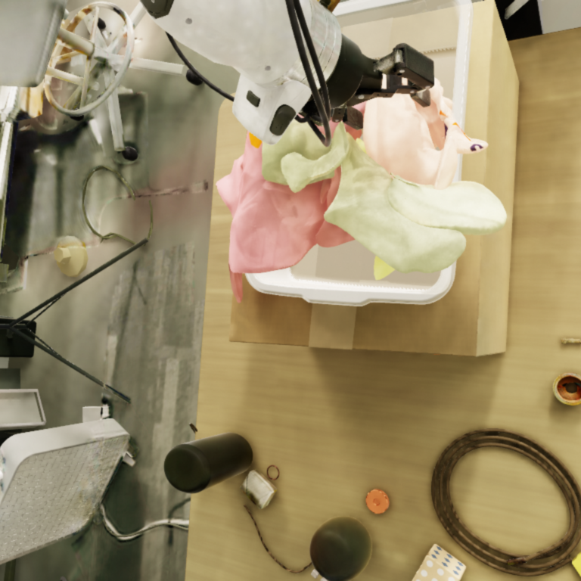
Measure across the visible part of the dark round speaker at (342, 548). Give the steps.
Physical span ≈ 10.8 cm
Edges: (309, 548), (372, 548)
Span in pixels = 372 − 309 = 63 px
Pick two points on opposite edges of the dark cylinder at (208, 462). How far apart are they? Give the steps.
Physical span ≈ 8.7 cm
Edges: (202, 438), (214, 485)
Span in pixels = √((214 − 202)² + (485 − 438)²) = 49 px
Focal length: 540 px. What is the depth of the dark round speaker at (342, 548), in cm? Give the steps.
Depth = focal length × physical span / span in pixels = 540 × 10.8 / 63 = 92.6 cm
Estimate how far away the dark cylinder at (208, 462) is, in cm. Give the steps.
Depth = focal length × physical span / span in pixels = 540 × 8.7 / 49 = 95.9 cm
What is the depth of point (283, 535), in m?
1.041
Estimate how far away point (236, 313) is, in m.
0.827
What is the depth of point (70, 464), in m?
1.960
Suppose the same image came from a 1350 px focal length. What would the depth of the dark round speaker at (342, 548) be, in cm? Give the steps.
Depth = focal length × physical span / span in pixels = 1350 × 10.8 / 63 = 231.4 cm
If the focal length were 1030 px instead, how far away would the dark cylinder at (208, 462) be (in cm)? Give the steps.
Depth = focal length × physical span / span in pixels = 1030 × 8.7 / 49 = 182.9 cm
